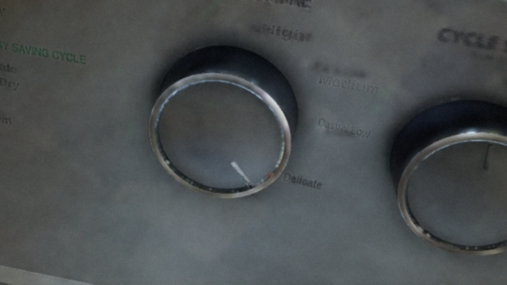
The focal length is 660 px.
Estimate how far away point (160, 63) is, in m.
0.238
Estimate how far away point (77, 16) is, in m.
0.234
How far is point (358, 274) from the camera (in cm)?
26.7
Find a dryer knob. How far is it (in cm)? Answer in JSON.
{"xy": [207, 131], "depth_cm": 22.2}
